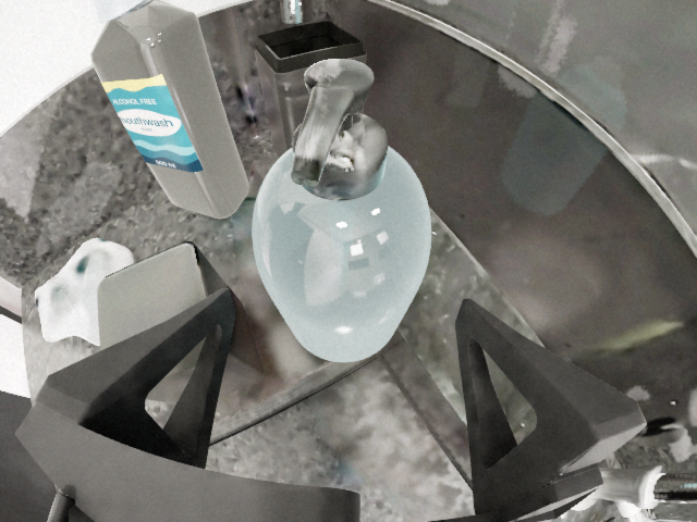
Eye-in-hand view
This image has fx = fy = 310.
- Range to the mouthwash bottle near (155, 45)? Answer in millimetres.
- About 115 millimetres.
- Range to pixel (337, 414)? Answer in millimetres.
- About 281 millimetres.
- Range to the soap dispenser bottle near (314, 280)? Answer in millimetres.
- About 97 millimetres.
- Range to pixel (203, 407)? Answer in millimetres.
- About 89 millimetres.
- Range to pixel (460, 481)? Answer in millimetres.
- About 246 millimetres.
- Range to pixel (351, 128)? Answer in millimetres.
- About 79 millimetres.
